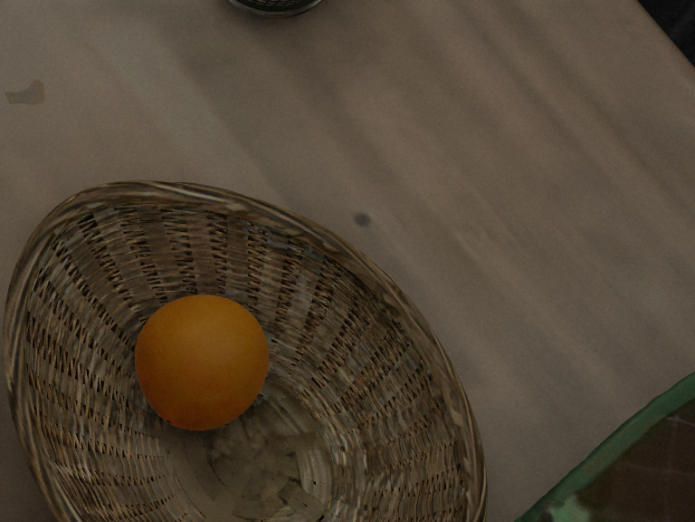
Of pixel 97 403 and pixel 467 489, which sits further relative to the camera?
pixel 97 403

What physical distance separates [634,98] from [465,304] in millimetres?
138

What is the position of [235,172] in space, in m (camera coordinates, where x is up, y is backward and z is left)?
(0.042, -0.902, 0.053)

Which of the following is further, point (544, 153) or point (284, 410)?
point (544, 153)

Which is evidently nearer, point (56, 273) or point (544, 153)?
point (56, 273)

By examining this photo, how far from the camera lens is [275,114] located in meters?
0.914

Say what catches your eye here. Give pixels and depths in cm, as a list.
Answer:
- wicker basket [275, 485]: 82.4 cm
- small orange sphere [206, 370]: 79.5 cm

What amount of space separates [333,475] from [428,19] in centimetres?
24.5

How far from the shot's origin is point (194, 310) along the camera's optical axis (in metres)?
0.804

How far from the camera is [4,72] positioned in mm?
910

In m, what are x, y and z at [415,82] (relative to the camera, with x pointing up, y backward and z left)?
(0.086, -0.926, -0.033)

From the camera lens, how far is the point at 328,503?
2.679 ft

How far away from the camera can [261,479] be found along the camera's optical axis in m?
0.827

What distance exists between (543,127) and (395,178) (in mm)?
78

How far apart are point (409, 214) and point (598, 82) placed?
0.119m

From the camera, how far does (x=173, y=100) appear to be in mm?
912

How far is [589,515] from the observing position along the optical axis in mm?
767

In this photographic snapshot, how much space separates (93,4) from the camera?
3.040 feet
